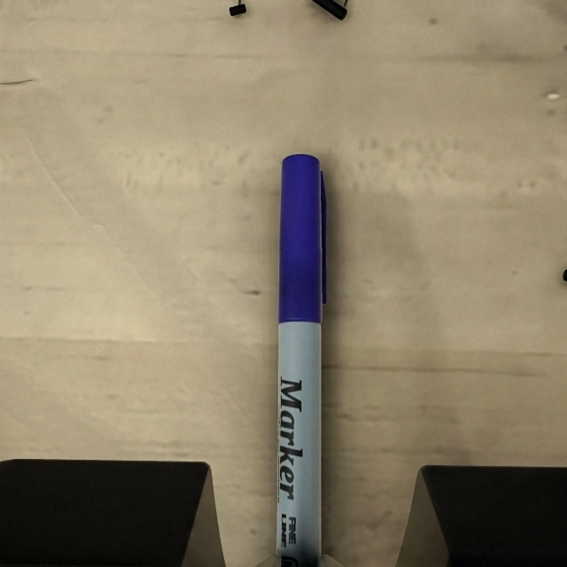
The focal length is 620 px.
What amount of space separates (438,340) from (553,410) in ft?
0.117

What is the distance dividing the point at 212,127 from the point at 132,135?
0.025m

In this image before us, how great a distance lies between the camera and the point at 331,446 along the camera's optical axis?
0.167 m

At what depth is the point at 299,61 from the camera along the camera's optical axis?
0.195 meters

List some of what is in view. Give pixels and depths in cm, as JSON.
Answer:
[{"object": "blue marker", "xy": [291, 441], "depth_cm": 15.4}, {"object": "black cylinder", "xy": [332, 9], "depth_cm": 19.6}]

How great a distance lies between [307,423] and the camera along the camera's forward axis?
0.155 m

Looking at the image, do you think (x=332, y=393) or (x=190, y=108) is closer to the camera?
(x=332, y=393)

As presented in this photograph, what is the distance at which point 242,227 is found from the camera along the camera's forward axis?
182mm

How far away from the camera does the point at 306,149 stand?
0.188 meters

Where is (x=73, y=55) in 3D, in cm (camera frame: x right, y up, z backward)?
(-6.7, 7.2, -19.7)

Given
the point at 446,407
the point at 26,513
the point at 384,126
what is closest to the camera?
the point at 26,513

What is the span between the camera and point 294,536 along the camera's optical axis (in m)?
0.149

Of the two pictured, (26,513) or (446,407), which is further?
(446,407)

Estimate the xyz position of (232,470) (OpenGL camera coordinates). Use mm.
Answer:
(-14, -50, -166)

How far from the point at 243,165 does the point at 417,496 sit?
0.483 feet

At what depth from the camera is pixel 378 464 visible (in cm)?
16.6

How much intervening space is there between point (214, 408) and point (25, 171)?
92 millimetres

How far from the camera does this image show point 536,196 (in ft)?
0.603
